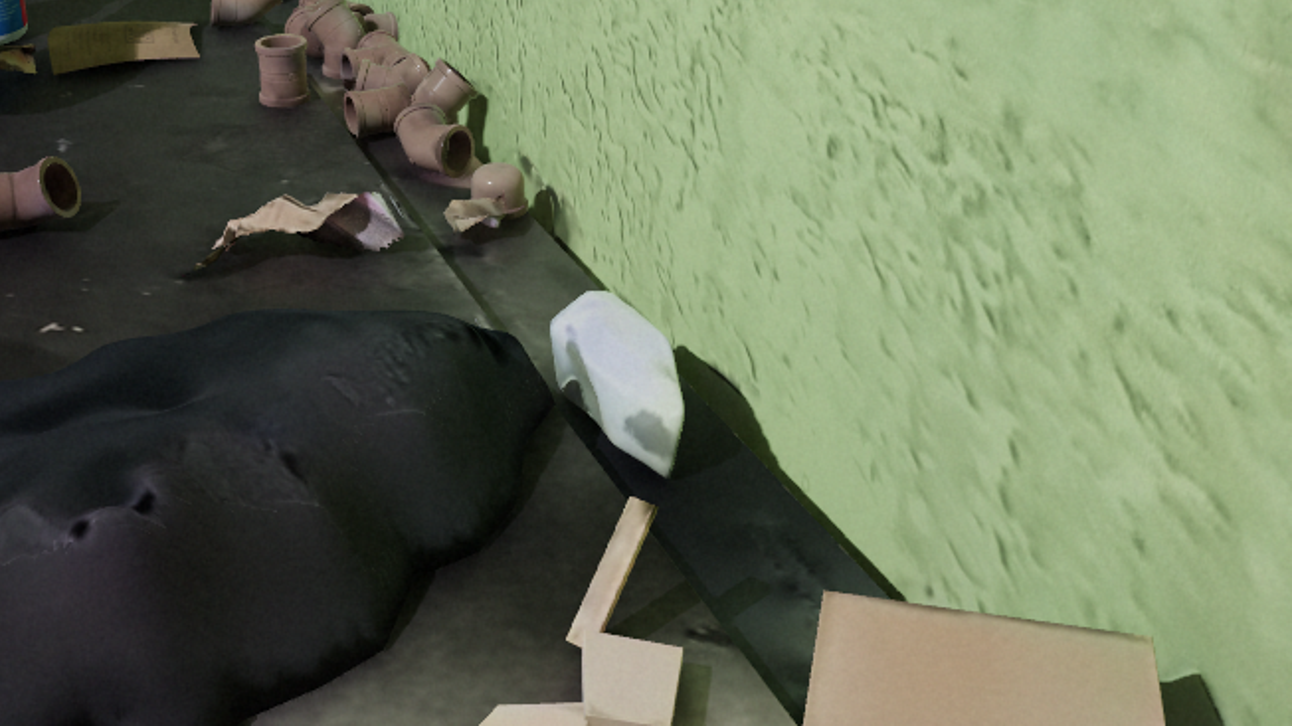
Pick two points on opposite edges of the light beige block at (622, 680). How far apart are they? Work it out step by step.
Physical span ≈ 3.2 cm
Edge pixels: (581, 677), (678, 686)
Span in the image = √((678 − 581)² + (686 − 677)²) = 97 px
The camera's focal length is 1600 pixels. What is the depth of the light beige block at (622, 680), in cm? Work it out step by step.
Depth = focal length × physical span ÷ span in the image = 1600 × 3.2 ÷ 97 = 52.8 cm
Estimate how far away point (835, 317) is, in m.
0.689
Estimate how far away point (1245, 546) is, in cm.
48.7
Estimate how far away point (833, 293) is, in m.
0.689
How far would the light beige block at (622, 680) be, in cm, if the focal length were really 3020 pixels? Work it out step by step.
Depth = focal length × physical span ÷ span in the image = 3020 × 3.2 ÷ 97 = 99.6 cm
